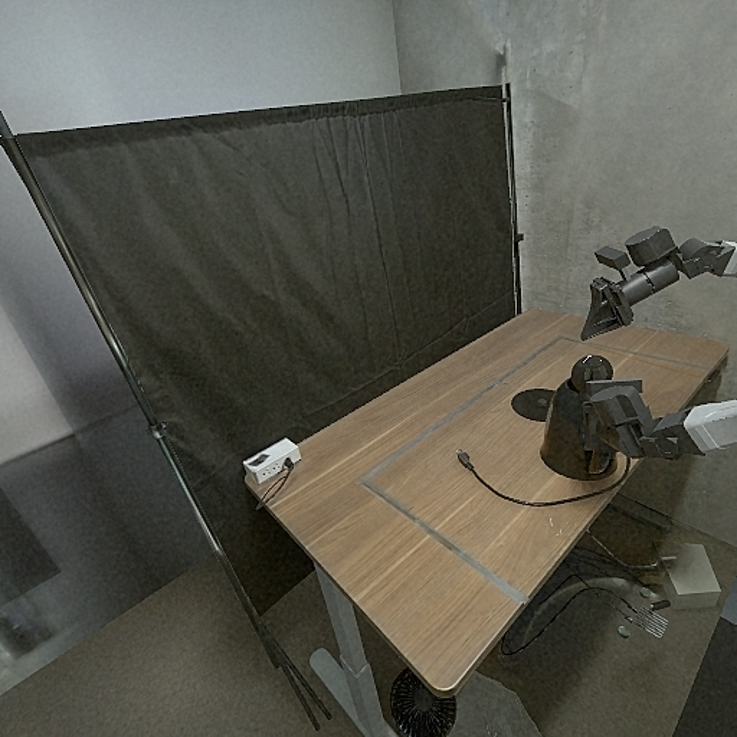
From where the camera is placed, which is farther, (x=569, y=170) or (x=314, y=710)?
(x=569, y=170)

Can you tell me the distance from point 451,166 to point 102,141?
41.67 inches

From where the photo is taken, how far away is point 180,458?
3.286 feet

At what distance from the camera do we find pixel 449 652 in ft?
2.27

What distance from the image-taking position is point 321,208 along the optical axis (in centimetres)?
110.9

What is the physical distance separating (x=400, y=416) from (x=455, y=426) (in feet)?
0.58

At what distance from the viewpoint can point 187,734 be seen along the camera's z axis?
4.560 feet

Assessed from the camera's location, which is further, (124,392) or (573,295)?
(573,295)

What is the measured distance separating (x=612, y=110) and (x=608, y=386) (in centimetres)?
116.3

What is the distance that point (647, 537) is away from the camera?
5.867 feet

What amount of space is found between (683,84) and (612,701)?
6.241 feet

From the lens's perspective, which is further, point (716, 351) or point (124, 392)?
point (124, 392)

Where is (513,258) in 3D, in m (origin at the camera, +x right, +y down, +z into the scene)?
(0.634, -0.483, 1.837)

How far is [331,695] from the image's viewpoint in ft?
4.69

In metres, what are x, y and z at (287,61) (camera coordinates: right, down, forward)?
(-0.320, -1.208, 1.647)

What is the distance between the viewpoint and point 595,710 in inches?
50.97

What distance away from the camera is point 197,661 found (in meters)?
1.60
